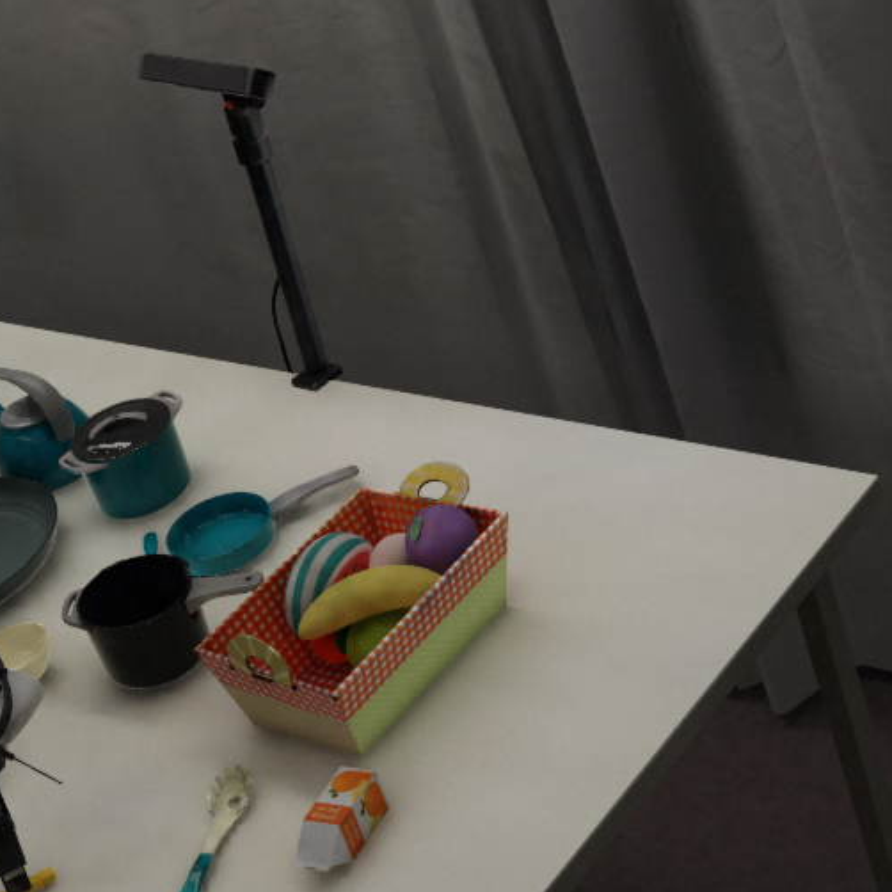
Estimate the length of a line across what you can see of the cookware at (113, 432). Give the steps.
Physical size: about 11.2 cm
Opposite edges: (71, 449), (168, 410)
Size in the image = sqrt((168 - 71)^2 + (449 - 410)^2) = 105 px
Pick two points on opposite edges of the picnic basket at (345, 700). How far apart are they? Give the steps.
Physical size: about 28.9 cm
Opposite edges: (254, 724), (479, 507)
Size in the image = sqrt((479 - 254)^2 + (724 - 507)^2) = 313 px
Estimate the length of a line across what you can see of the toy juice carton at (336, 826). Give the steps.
Physical size: about 10.2 cm
Opposite edges: (309, 868), (374, 771)
Size in the image = sqrt((374 - 309)^2 + (868 - 771)^2) = 117 px
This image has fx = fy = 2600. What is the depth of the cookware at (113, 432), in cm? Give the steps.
Depth = focal length * physical size / size in the image = 2600 * 11.2 / 105 = 277.3 cm
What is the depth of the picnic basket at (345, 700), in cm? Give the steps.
Depth = focal length * physical size / size in the image = 2600 * 28.9 / 313 = 240.1 cm
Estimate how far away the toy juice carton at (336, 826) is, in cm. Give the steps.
Depth = focal length * physical size / size in the image = 2600 * 10.2 / 117 = 226.7 cm
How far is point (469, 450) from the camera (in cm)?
273.7
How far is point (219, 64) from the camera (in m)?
2.750
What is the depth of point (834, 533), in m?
2.444
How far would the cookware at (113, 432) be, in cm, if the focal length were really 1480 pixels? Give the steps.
Depth = focal length * physical size / size in the image = 1480 * 11.2 / 105 = 157.9 cm
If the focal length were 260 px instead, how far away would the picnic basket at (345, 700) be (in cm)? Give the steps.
Depth = focal length * physical size / size in the image = 260 * 28.9 / 313 = 24.0 cm
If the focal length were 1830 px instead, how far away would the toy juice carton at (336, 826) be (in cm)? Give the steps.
Depth = focal length * physical size / size in the image = 1830 * 10.2 / 117 = 159.5 cm
